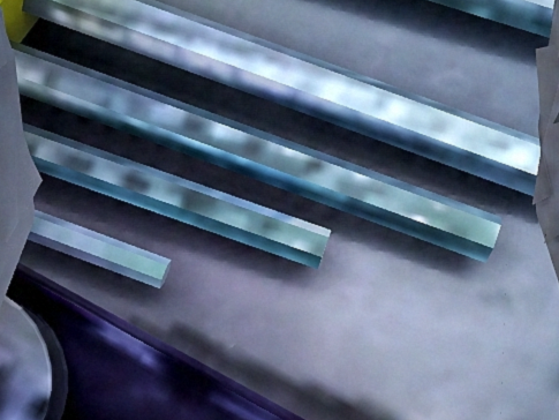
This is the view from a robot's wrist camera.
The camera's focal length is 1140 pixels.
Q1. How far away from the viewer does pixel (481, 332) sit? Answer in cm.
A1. 12.0 cm

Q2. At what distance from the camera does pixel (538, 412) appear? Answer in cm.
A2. 11.8 cm

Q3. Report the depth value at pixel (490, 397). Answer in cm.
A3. 11.9 cm

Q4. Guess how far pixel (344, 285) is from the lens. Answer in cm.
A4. 12.1 cm

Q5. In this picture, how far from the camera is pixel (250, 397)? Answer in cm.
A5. 12.9 cm

